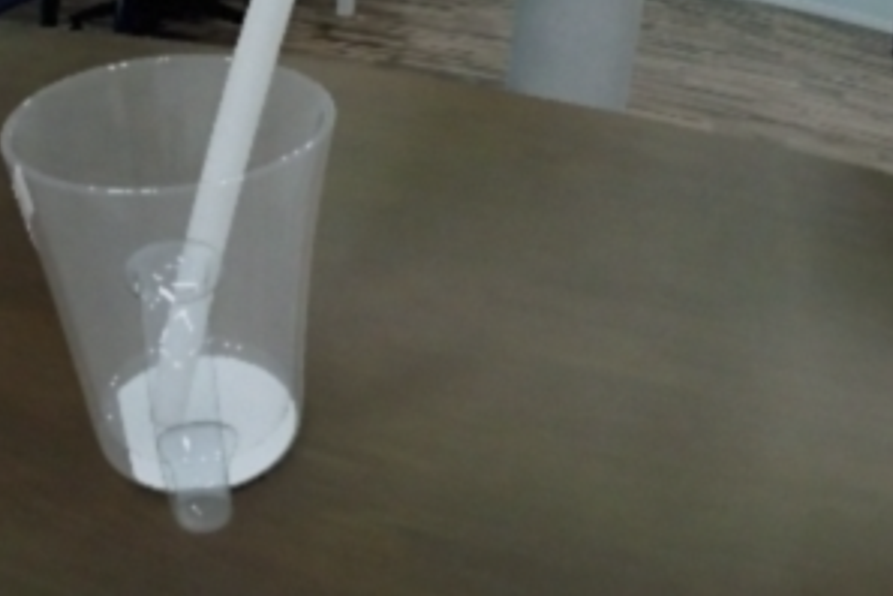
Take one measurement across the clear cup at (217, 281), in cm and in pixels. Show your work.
Real size ≈ 12.1 cm
Edge pixels: (144, 57), (277, 463)
Size in the image = sqrt((277 - 144)^2 + (463 - 57)^2) = 427 px
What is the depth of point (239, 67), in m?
0.226
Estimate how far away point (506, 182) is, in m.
0.416
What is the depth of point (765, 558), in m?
0.241
